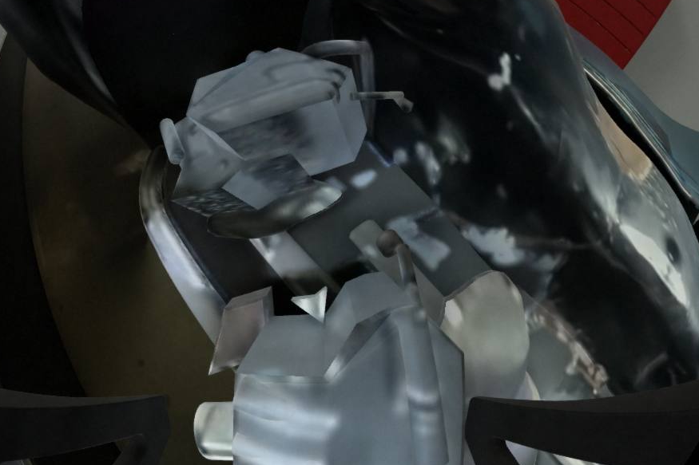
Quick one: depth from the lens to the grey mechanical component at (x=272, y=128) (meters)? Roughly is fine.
Around 0.10m
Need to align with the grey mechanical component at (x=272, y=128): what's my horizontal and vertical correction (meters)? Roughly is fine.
0.02m left; 0.09m up
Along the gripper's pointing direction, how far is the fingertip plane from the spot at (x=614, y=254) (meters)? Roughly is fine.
Around 0.03m
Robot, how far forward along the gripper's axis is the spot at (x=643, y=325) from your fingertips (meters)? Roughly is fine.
Around 0.03m
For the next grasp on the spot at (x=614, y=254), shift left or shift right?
Right
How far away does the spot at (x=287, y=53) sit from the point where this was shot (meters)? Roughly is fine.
Around 0.11m
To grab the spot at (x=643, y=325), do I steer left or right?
Right
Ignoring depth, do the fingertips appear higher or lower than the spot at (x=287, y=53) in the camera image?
Lower
